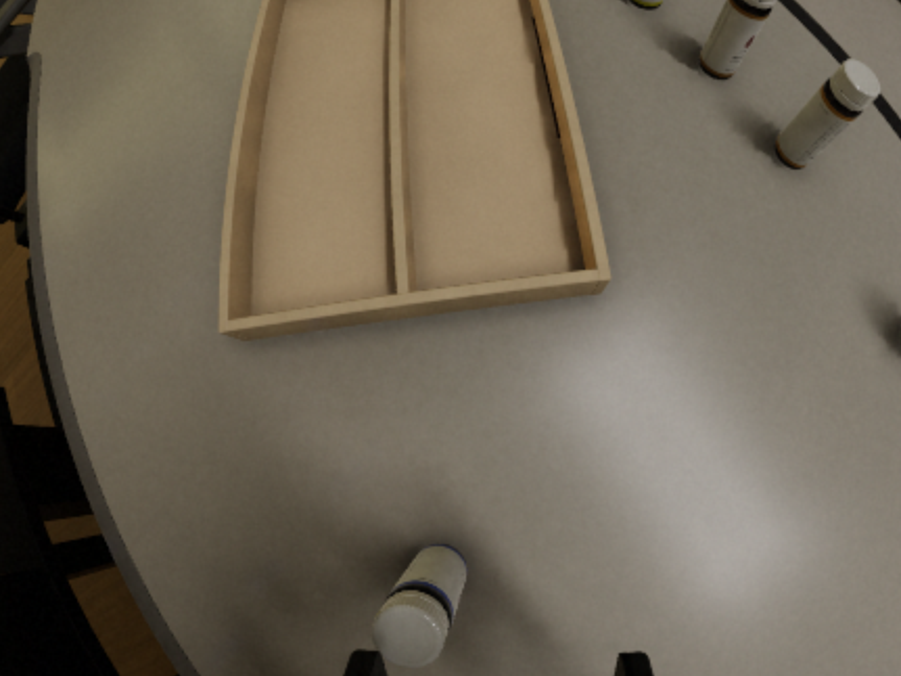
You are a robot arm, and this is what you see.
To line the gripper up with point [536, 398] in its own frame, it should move 0.01 m right and 0.02 m up.
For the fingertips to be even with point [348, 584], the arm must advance 0.09 m.
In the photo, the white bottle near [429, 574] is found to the left of the gripper.
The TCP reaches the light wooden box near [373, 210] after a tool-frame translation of 0.07 m left, 0.11 m up and 0.16 m forward.
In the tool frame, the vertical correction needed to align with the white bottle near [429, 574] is 0.02 m down.
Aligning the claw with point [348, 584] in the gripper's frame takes 0.08 m left and 0.06 m down.
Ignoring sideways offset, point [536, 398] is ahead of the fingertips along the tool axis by 0.13 m.
